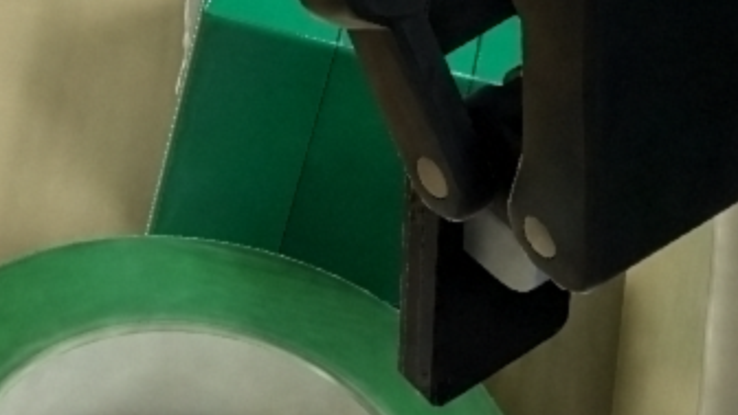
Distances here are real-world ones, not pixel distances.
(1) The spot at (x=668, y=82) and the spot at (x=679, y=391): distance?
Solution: 27.2 centimetres
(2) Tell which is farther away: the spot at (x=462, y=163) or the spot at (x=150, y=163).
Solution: the spot at (x=150, y=163)
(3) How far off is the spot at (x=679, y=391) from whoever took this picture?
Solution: 78.7 centimetres
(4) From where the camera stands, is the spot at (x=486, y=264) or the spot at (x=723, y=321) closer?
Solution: the spot at (x=486, y=264)
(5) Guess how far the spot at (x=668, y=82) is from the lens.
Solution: 51.9 centimetres
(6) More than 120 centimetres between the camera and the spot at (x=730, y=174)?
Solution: no
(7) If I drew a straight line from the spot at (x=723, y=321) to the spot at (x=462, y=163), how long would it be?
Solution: 23.8 centimetres
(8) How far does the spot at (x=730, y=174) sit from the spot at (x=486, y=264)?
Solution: 3.7 centimetres
